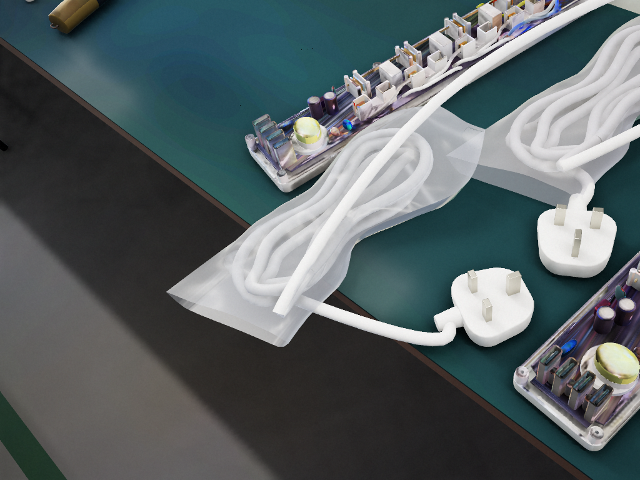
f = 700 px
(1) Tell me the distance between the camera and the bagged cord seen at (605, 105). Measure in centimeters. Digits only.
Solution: 50.7
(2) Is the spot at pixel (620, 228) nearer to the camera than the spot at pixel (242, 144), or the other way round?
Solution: spot at pixel (620, 228)
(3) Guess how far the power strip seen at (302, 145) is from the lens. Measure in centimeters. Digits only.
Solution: 54.1
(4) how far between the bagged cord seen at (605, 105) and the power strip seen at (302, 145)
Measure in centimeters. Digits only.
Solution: 22.5
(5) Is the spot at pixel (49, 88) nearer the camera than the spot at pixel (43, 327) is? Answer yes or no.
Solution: No
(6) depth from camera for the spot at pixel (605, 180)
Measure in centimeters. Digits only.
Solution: 49.7
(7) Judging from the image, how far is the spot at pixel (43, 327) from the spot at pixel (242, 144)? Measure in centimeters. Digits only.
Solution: 102.5
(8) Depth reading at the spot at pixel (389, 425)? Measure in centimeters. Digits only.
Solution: 118.3
